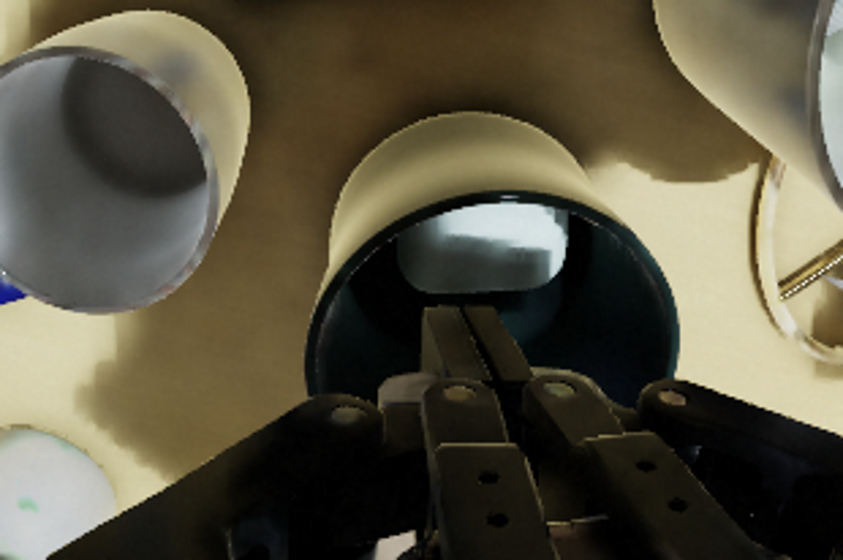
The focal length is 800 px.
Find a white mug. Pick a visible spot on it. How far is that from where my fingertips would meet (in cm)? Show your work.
Where the fingertips would meet: at (455, 350), depth: about 16.8 cm
White mug: at (123, 159), depth: about 28.2 cm
Ahead = object depth - fingertip depth = 28.2 - 16.8 = 11.4 cm
Right of the fingertips: about -9.8 cm
Down from the fingertips: about -5.1 cm
Distance = sqrt(ahead^2 + right^2 + down^2) = sqrt(11.4^2 + (-9.8)^2 + (-5.1)^2) = 15.9 cm
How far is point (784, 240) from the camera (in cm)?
28.1
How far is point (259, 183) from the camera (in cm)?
28.8
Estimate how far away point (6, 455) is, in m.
0.32
